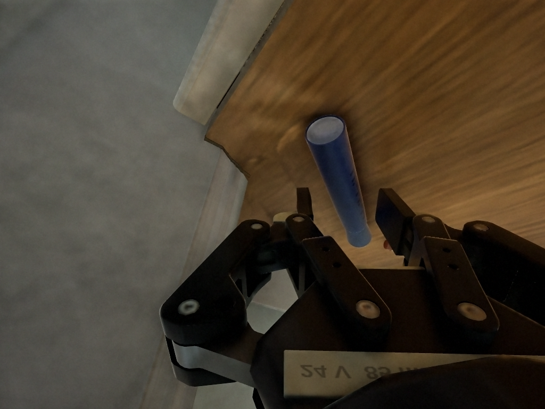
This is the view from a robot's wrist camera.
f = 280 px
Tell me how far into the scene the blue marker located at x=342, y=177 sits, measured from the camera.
0.142 metres.
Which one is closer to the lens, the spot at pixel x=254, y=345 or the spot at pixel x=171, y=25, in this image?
The spot at pixel x=254, y=345.
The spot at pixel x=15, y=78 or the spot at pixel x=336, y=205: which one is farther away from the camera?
The spot at pixel x=336, y=205.
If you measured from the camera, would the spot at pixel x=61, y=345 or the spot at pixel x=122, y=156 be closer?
The spot at pixel x=61, y=345.
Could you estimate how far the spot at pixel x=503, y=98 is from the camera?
0.111 metres.
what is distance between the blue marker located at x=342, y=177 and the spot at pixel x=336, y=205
0.030 metres.
